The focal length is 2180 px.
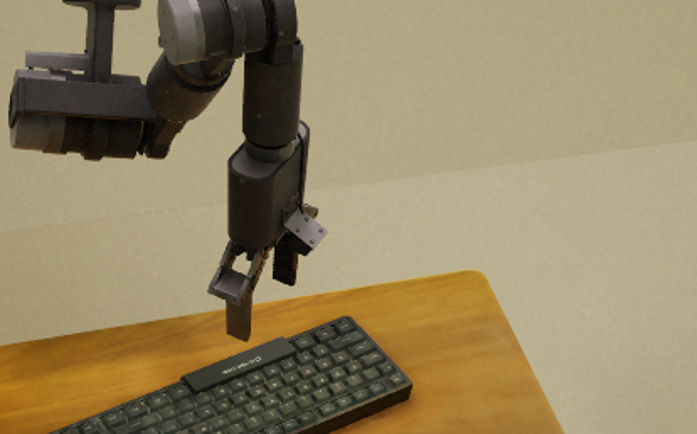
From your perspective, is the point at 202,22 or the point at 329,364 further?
the point at 329,364

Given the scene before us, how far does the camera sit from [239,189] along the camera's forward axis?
1.83 meters

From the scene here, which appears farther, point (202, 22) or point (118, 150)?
point (118, 150)

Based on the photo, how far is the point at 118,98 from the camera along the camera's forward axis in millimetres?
1980

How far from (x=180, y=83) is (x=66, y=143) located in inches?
7.93

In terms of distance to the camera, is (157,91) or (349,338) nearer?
(157,91)

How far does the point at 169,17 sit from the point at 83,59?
1.068 feet

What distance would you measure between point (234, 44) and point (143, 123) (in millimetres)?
313

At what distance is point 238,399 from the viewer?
2088mm

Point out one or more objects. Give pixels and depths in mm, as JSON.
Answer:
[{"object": "black keyboard", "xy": [280, 401], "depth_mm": 2094}]

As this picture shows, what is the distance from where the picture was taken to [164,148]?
2020 mm

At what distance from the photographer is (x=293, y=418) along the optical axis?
207.5 centimetres

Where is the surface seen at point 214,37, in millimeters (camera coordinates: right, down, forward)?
(-105, -141, 1716)

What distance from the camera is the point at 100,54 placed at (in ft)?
6.54

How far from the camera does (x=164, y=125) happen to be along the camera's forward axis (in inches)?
77.17

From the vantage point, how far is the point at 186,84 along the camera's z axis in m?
1.84

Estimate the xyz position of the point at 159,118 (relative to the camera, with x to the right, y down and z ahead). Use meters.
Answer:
(-0.171, -0.089, 1.978)

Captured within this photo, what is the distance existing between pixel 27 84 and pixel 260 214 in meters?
0.27
